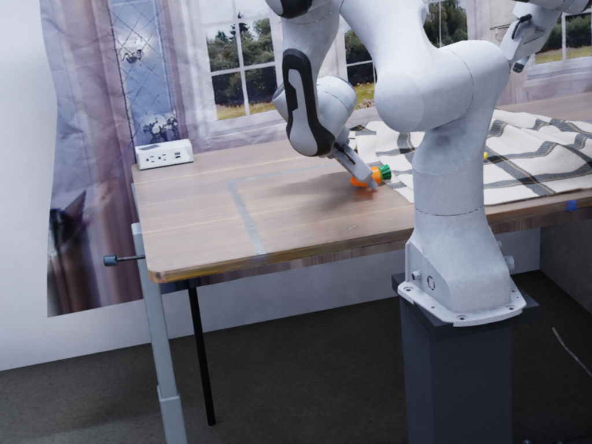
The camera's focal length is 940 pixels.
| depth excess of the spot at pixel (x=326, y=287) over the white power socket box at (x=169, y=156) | 4 feet. |
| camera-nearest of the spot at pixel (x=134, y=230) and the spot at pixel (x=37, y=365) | The spot at pixel (x=134, y=230). |
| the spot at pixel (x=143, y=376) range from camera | 10 feet. |
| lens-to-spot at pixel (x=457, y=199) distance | 5 feet. |
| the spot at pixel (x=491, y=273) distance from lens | 5 feet. |
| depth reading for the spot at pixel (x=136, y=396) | 10 feet. |
